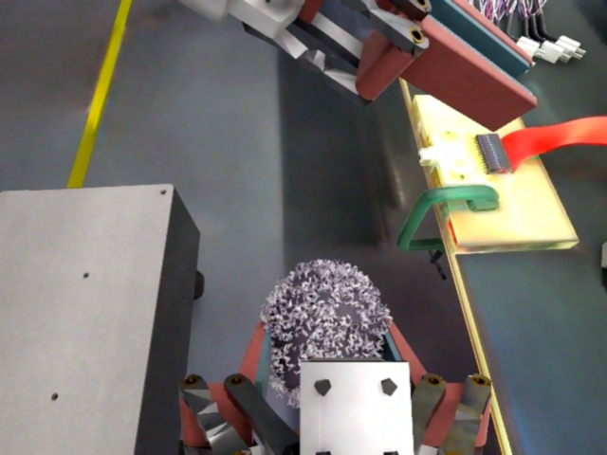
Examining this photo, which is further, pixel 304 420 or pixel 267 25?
pixel 267 25

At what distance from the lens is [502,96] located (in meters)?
0.15

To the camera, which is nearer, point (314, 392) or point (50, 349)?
point (314, 392)

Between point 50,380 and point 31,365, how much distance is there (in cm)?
4.2

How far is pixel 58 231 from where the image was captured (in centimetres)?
64.8

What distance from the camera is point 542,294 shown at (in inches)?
8.80

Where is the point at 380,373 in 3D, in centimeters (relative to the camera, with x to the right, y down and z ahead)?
(1.9, 3.6, 8.8)

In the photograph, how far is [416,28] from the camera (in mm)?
113

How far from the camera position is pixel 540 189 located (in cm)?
24.9

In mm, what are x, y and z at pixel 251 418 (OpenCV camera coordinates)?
(-18, 66, 124)

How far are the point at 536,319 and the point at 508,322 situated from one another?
17 mm

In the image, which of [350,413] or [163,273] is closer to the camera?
[350,413]

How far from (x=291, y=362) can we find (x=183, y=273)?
580mm

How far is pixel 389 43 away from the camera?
116 mm

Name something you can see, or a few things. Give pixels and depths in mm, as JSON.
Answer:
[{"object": "red ribbon cable", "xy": [521, 148], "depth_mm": 258}, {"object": "green clamp", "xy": [487, 196], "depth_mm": 232}, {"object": "scourer", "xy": [337, 326], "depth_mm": 188}, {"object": "black wire harness", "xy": [542, 21], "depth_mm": 345}]

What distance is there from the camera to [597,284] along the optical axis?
0.23 meters

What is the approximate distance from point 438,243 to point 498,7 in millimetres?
272

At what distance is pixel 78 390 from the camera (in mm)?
520
